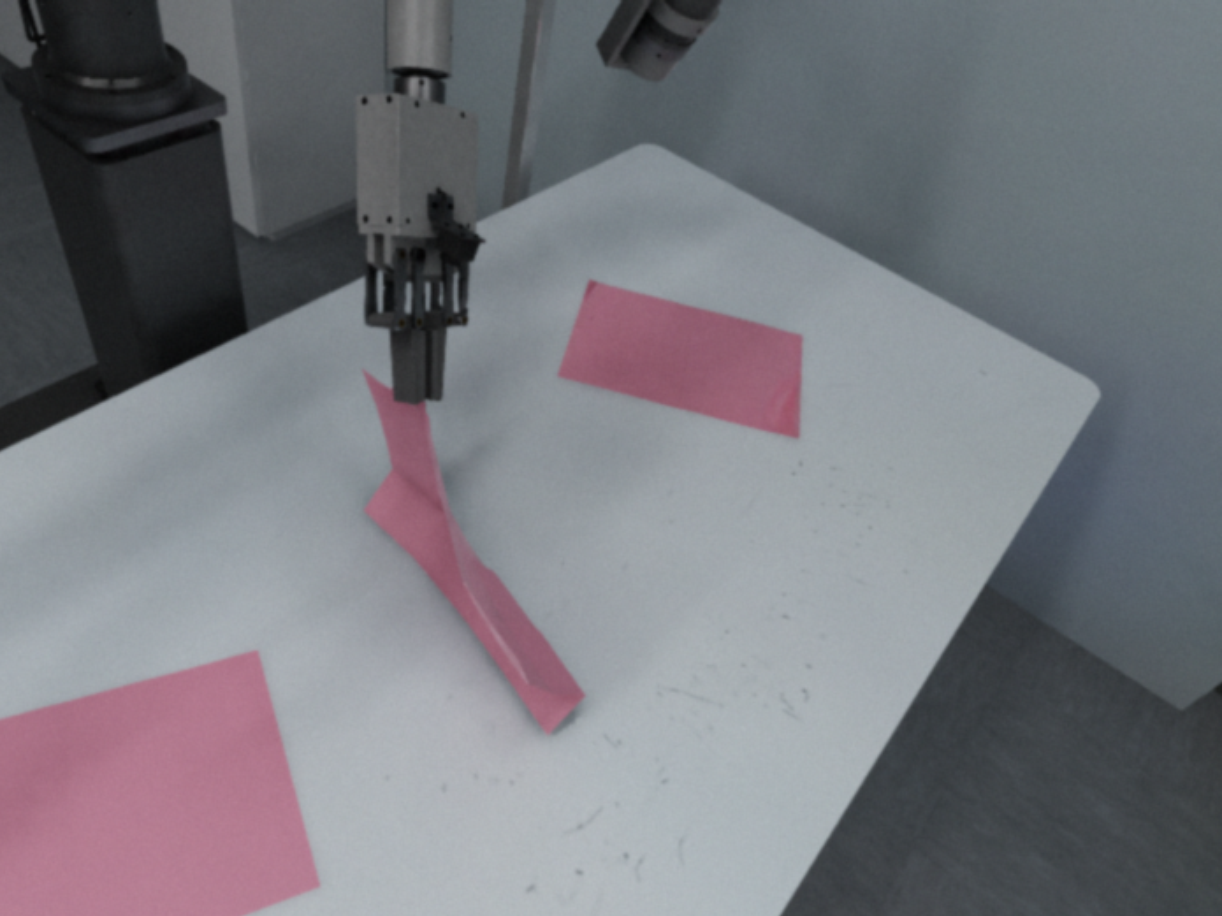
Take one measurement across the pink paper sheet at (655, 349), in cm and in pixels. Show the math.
Actual size ≈ 29.8 cm
Edge pixels: (573, 328), (801, 387)
Size in pixels = √((801 − 573)² + (387 − 328)²) = 236 px
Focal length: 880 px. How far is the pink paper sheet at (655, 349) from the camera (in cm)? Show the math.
Distance from the camera = focal length × actual size / size in pixels = 880 × 29.8 / 236 = 111.1 cm
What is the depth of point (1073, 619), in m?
1.936
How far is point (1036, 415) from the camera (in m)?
1.159
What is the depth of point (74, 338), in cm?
207.0
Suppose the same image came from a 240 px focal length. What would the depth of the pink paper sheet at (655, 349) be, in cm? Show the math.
Distance from the camera = focal length × actual size / size in pixels = 240 × 29.8 / 236 = 30.3 cm
